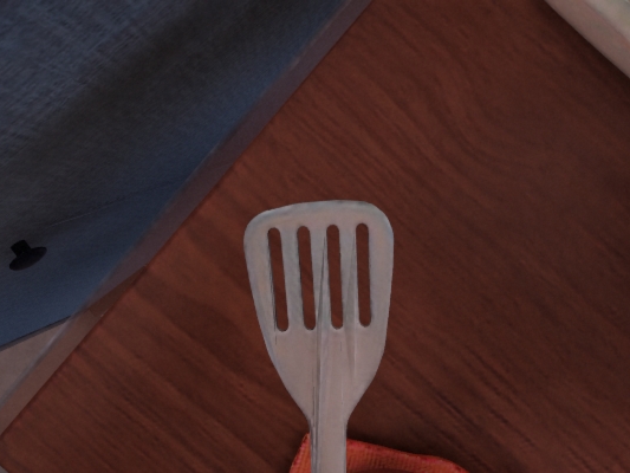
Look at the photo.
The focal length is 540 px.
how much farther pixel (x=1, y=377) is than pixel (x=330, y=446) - 32.4 inches.
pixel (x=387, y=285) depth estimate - 5.2 inches.
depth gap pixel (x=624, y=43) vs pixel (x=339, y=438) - 2.3 inches.
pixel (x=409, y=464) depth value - 8.4 inches.
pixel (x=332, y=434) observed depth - 5.4 inches.
